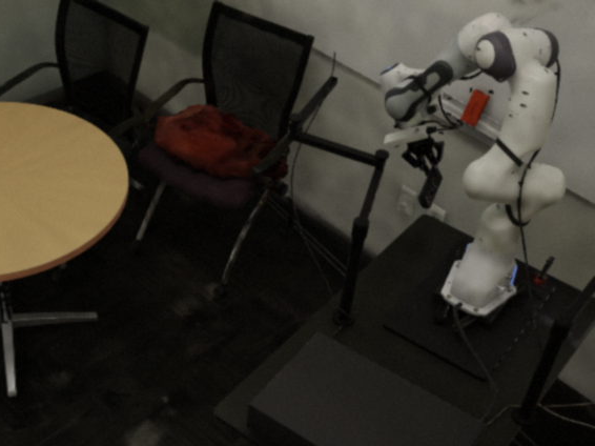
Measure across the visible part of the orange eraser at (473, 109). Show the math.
Real size: about 11.4 cm
Edges: (467, 124), (482, 92)
Size in the image = sqrt((482 - 467)^2 + (124 - 92)^2) = 35 px
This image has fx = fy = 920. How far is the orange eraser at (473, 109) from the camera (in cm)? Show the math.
Distance from the camera = focal length * real size / size in the image = 920 * 11.4 / 35 = 299.7 cm
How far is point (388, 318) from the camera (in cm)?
246.3
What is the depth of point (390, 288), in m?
2.567
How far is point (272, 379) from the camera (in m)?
2.188
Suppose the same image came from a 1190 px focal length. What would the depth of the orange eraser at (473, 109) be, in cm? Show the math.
Distance from the camera = focal length * real size / size in the image = 1190 * 11.4 / 35 = 387.6 cm
